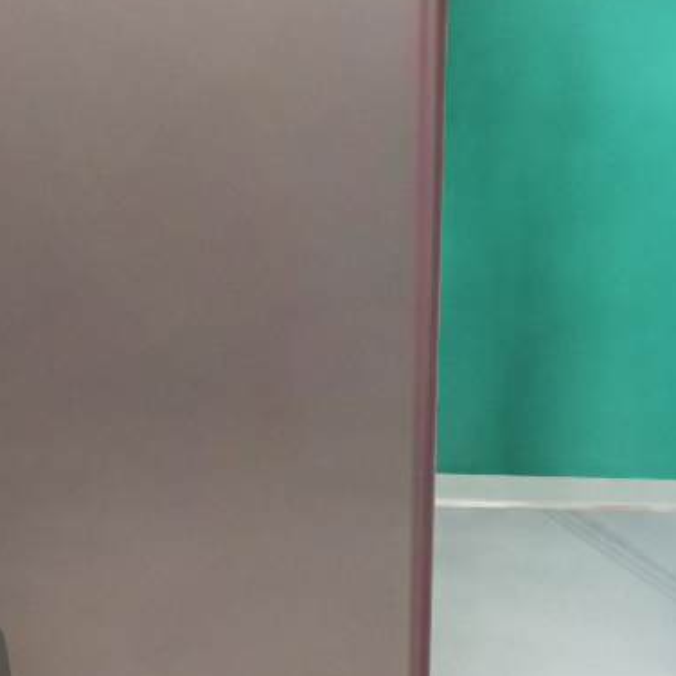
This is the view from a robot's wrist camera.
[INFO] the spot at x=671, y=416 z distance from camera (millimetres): 348
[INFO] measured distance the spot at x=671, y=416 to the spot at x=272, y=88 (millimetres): 173
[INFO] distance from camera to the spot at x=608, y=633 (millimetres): 303
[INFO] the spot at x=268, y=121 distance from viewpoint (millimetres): 208
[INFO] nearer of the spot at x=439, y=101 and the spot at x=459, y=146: spot at x=439, y=101
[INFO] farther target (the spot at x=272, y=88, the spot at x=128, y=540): spot at x=128, y=540
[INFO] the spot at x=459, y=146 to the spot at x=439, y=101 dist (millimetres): 121
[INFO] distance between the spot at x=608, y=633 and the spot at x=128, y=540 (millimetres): 111
